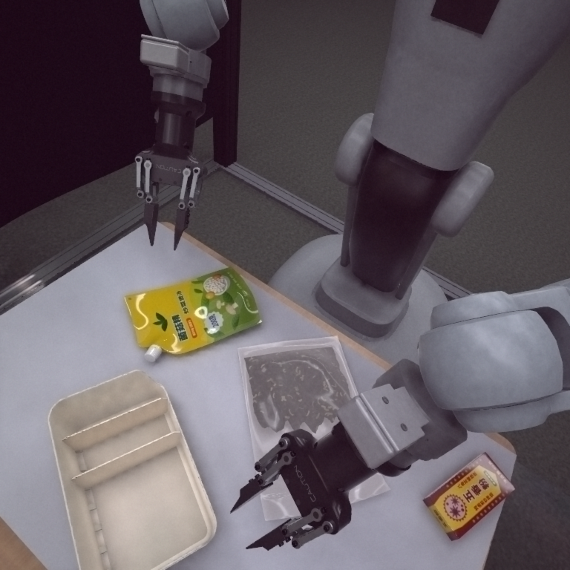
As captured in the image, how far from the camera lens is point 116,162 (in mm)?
1834

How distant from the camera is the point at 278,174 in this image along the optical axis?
1988 millimetres

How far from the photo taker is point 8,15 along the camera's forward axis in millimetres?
1213

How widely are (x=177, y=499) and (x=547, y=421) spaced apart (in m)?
1.307

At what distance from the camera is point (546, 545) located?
43.67 inches

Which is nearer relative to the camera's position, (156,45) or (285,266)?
(156,45)

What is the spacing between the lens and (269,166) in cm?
202.0

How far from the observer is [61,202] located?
1.689 m

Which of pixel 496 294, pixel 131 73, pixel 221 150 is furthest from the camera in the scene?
pixel 221 150

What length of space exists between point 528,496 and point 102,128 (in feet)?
6.602

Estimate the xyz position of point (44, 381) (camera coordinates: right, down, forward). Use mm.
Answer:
(-363, 147, 610)

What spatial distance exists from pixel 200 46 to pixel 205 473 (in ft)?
1.837

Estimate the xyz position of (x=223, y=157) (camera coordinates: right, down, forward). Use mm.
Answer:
(-294, -604, 1911)

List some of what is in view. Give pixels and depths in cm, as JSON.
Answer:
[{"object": "cream divided bin", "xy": [112, 455], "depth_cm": 55.6}, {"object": "yellow spouted pouch", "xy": [198, 301], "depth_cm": 70.5}]

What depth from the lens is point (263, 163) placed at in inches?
79.90

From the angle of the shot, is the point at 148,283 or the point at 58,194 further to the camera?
the point at 58,194

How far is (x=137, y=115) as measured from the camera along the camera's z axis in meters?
1.787

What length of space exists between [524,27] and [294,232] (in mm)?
1301
